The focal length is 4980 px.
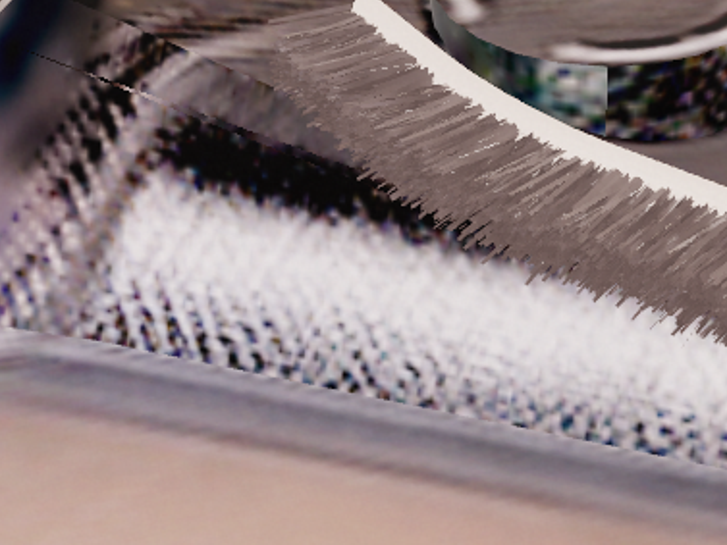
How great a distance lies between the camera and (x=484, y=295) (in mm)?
726

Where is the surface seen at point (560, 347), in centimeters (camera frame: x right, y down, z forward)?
(2.9, 1.1, 72.5)

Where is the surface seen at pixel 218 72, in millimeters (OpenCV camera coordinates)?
(-21, -30, 734)

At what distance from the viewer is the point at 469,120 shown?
0.632m

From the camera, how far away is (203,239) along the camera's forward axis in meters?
0.740

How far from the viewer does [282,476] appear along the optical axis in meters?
0.723

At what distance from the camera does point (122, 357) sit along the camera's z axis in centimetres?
74.7

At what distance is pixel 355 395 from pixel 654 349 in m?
0.048

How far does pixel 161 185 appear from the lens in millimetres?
740

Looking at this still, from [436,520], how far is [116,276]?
2.66 inches

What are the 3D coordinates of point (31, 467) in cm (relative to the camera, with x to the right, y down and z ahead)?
(-4.8, 2.8, 72.8)

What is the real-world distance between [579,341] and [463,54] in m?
0.050

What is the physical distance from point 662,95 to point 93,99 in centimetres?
8.4

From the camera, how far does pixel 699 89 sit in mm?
737

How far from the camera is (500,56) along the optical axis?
0.737 meters

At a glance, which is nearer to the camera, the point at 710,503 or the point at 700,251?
the point at 700,251

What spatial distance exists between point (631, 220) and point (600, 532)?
0.103 meters

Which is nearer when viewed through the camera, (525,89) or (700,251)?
(700,251)

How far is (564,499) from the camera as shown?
717 millimetres

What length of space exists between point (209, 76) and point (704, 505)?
0.097 m
